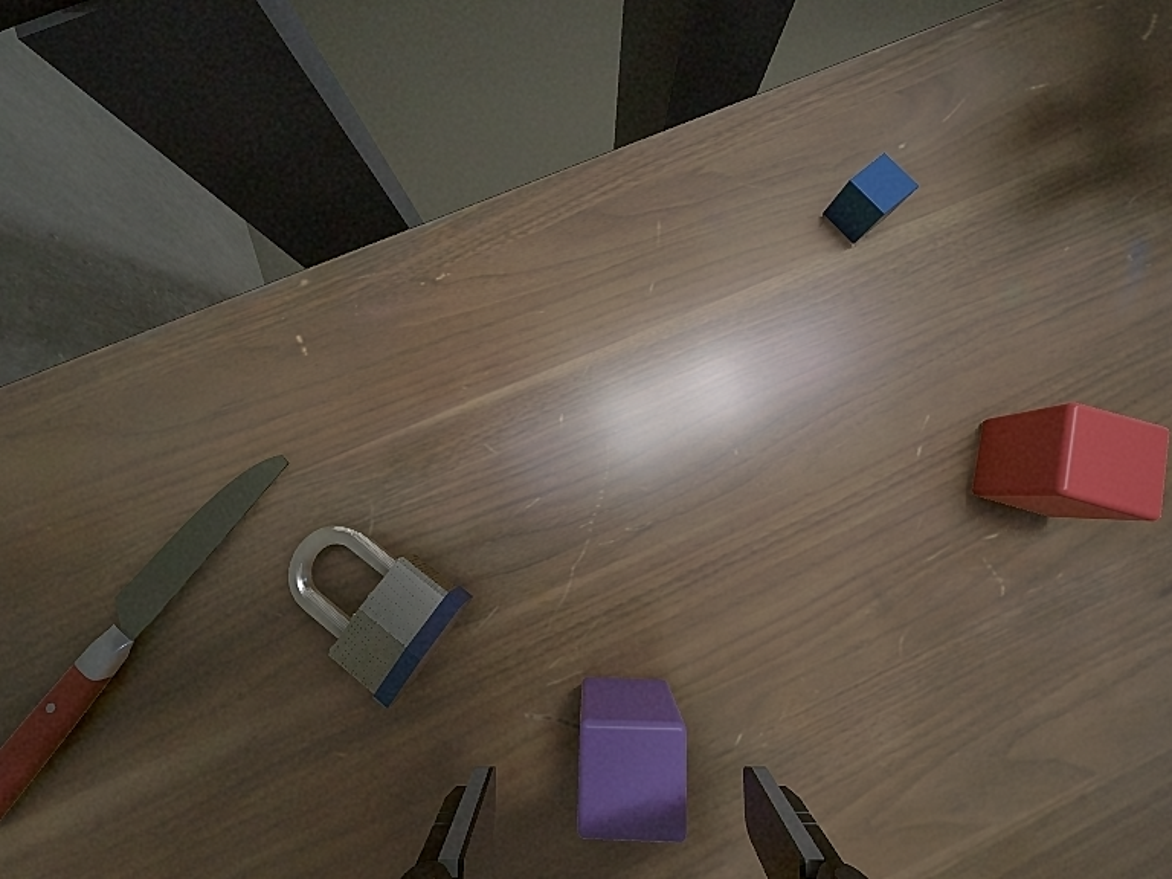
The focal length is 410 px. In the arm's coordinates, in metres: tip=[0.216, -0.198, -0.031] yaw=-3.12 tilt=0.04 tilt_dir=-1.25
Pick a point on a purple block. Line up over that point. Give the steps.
Purple block: at (640, 719)
Where the gripper would land: (616, 764)
Offset right in the image ≈ 0.009 m
Offset up in the image ≈ 0.015 m
Image right, in the arm's axes = (cos(yaw), sin(yaw)) = (cos(-3.12), sin(-3.12)) = (-1.000, -0.022)
Image up, in the arm's axes = (-sin(yaw), cos(yaw)) = (0.022, -1.000)
Move = offset right × image right + offset up × image up = 0.009 × (-1.000, -0.022) + 0.015 × (0.022, -1.000) = (-0.009, -0.015) m
New position = tip + move = (0.216, -0.198) + (-0.009, -0.015) = (0.207, -0.213) m
Distance to move = √((-0.009)² + (-0.015)²) = 0.017 m
Lined up to begin with (within 0.02 m)? 0.017 < 0.02, so yes
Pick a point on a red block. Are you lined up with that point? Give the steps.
Red block: at (1064, 453)
Where the gripper would land: (616, 764)
Offset right in the image ≈ 0.189 m
Offset up in the image ≈ 0.118 m
Image right, in the arm's axes = (cos(yaw), sin(yaw)) = (cos(-3.12), sin(-3.12)) = (-1.000, -0.022)
Image up, in the arm's axes = (-sin(yaw), cos(yaw)) = (0.022, -1.000)
Move = offset right × image right + offset up × image up = 0.189 × (-1.000, -0.022) + 0.118 × (0.022, -1.000) = (-0.186, -0.122) m
New position = tip + move = (0.216, -0.198) + (-0.186, -0.122) = (0.030, -0.320) m
Distance to move = √((-0.186)² + (-0.122)²) = 0.222 m
Lined up (within 0.02 m)? 0.222 ≥ 0.02, so no
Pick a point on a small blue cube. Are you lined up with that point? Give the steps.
Small blue cube: at (885, 189)
Where the gripper would land: (616, 764)
Offset right in the image ≈ 0.139 m
Offset up in the image ≈ 0.253 m
Image right, in the arm's axes = (cos(yaw), sin(yaw)) = (cos(-3.12), sin(-3.12)) = (-1.000, -0.022)
Image up, in the arm's axes = (-sin(yaw), cos(yaw)) = (0.022, -1.000)
Move = offset right × image right + offset up × image up = 0.139 × (-1.000, -0.022) + 0.253 × (0.022, -1.000) = (-0.133, -0.256) m
New position = tip + move = (0.216, -0.198) + (-0.133, -0.256) = (0.083, -0.454) m
Distance to move = √((-0.133)² + (-0.256)²) = 0.288 m
Lined up (within 0.02 m)? 0.288 ≥ 0.02, so no
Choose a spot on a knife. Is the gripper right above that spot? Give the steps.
Knife: at (162, 583)
Where the gripper would land: (616, 764)
Offset right in the image ≈ -0.222 m
Offset up in the image ≈ 0.059 m
Image right, in the arm's axes = (cos(yaw), sin(yaw)) = (cos(-3.12), sin(-3.12)) = (-1.000, -0.022)
Image up, in the arm's axes = (-sin(yaw), cos(yaw)) = (0.022, -1.000)
Move = offset right × image right + offset up × image up = -0.222 × (-1.000, -0.022) + 0.059 × (0.022, -1.000) = (0.223, -0.054) m
New position = tip + move = (0.216, -0.198) + (0.223, -0.054) = (0.439, -0.252) m
Distance to move = √(0.223² + (-0.054)²) = 0.229 m
Lined up (within 0.02 m)? 0.229 ≥ 0.02, so no
